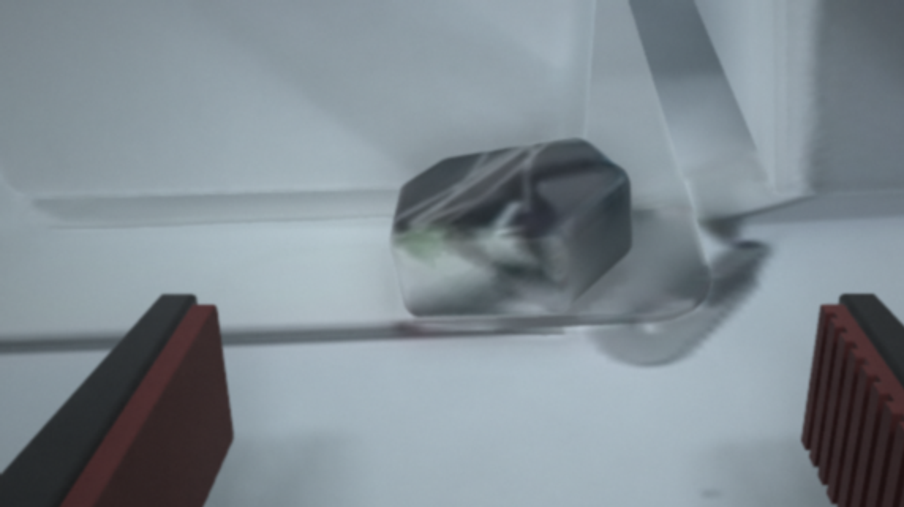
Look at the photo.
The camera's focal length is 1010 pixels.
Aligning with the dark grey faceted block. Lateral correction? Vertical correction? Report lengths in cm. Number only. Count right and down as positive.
-0.2, 0.0
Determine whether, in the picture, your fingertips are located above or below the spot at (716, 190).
Below
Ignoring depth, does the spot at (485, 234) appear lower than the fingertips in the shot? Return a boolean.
False
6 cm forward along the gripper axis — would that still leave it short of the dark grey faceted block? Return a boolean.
False
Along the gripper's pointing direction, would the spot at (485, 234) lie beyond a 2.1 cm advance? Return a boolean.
True
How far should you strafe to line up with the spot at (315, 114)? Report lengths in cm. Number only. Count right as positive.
-3.9
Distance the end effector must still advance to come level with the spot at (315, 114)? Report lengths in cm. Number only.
6.3
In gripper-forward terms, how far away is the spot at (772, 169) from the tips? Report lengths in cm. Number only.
8.9
